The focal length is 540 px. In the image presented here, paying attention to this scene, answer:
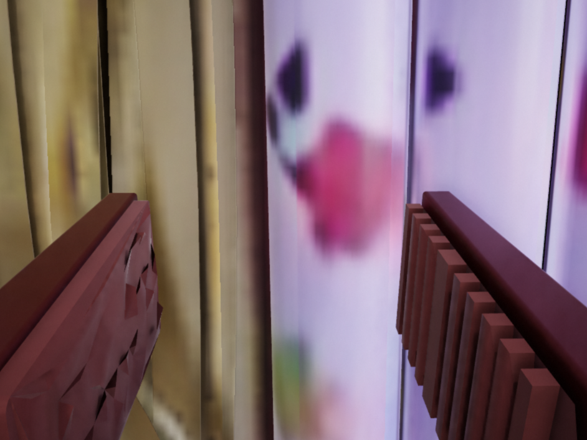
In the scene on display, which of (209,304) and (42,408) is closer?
(42,408)

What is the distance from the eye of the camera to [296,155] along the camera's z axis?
0.097 meters

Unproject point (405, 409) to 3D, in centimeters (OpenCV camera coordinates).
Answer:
(2.4, 4.1, 11.8)

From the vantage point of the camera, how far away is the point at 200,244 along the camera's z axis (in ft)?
0.396

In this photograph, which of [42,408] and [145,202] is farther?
[145,202]

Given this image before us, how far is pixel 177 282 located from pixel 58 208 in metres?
0.030

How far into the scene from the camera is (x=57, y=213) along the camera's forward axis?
0.115 meters

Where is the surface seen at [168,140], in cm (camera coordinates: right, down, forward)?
(-2.6, -1.6, 11.1)

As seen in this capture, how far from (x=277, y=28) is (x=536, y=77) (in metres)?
0.046

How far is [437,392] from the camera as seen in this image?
0.206ft

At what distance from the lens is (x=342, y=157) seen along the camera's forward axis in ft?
0.309

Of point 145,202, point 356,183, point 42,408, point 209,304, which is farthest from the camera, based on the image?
point 209,304

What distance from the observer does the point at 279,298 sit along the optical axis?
0.351 feet

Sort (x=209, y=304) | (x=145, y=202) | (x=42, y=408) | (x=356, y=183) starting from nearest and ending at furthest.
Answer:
(x=42, y=408)
(x=145, y=202)
(x=356, y=183)
(x=209, y=304)

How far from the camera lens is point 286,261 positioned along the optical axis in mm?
103

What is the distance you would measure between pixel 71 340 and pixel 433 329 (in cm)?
3.9

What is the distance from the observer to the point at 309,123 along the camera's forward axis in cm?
9.4

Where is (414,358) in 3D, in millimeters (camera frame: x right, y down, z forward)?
(16, 19, 73)

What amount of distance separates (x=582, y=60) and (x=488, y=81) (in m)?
0.024

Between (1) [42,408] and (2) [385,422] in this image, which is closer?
(1) [42,408]

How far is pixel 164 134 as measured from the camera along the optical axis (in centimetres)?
11.1

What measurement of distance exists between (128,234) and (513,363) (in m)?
0.044
